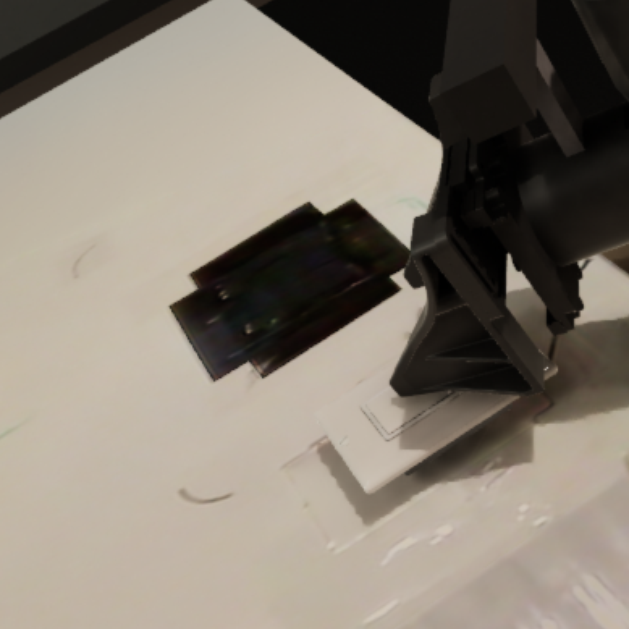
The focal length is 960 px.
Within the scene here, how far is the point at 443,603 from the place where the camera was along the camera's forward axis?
1.373 feet

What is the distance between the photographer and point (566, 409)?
47.1cm

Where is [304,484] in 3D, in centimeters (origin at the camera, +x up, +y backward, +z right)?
(-8.9, -50.3, -0.5)

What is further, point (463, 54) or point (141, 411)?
point (141, 411)

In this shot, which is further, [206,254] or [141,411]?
[206,254]

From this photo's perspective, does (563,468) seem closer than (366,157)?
Yes

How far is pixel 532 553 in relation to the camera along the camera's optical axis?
1.375ft

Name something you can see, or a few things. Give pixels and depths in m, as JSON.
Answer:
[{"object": "white switch rocker", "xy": [388, 408], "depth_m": 0.477}]

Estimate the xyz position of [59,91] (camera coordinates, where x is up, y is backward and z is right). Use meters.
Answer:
(0.240, -1.060, -0.274)

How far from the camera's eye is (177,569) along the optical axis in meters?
0.494

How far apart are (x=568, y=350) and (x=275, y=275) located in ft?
0.738

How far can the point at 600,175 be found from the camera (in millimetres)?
383

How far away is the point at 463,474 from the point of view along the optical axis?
1.531 ft

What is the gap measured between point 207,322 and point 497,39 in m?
0.347

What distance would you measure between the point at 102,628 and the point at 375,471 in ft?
0.534

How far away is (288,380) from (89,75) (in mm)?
618

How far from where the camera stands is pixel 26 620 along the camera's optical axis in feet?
1.673

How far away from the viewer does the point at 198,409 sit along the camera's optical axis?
58.1cm
